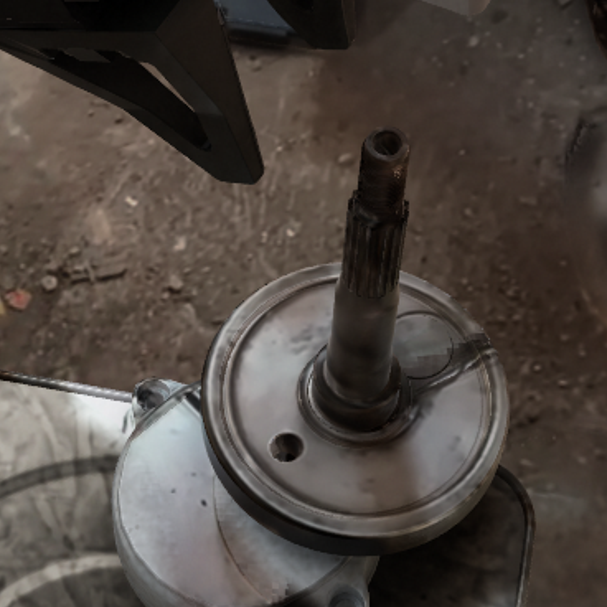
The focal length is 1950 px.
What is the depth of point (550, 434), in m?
0.94
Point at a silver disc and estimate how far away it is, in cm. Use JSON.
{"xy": [320, 365], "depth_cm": 61.4}
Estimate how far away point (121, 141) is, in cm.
105.4
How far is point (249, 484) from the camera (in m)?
0.61
